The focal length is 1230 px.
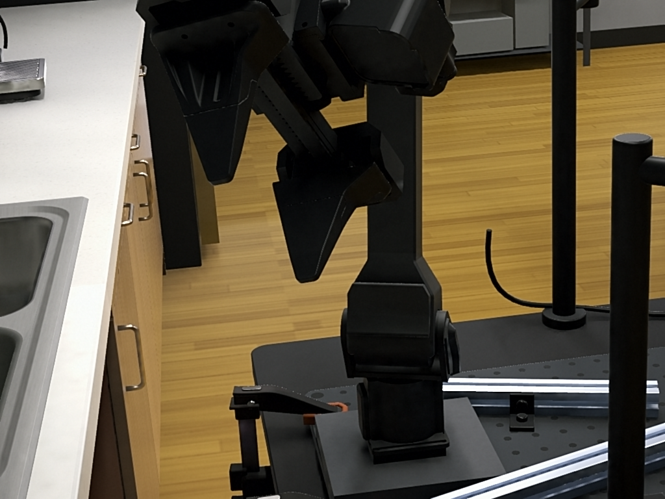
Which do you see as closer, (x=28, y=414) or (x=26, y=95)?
(x=28, y=414)

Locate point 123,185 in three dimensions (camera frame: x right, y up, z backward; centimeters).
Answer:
(-30.7, 9.4, -179.7)

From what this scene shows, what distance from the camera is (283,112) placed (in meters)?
0.621

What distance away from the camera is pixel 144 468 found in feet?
6.865

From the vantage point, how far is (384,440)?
1012 mm

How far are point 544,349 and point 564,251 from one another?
0.349 ft

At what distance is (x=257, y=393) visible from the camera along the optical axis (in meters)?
1.121

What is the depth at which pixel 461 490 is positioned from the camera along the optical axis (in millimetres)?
954

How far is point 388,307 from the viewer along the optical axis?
948 mm

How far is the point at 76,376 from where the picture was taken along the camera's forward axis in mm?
1139

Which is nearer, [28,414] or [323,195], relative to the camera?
[323,195]

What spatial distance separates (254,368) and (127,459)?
663mm

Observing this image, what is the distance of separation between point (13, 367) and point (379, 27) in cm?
71.5

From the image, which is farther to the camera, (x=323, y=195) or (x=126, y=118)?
(x=126, y=118)

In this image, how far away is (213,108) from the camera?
549 mm

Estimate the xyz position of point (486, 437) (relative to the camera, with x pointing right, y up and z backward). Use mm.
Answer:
(131, -159, -1038)

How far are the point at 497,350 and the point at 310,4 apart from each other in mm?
737
